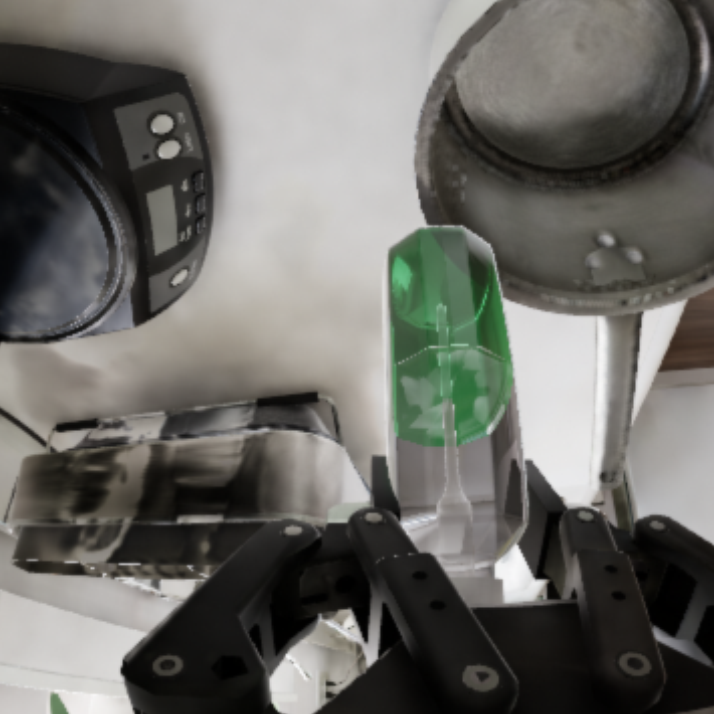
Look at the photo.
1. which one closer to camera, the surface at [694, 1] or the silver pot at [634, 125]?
The surface at [694, 1].
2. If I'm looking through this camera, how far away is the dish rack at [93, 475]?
38.6 centimeters.
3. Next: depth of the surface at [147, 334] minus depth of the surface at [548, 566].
24.0 centimeters.
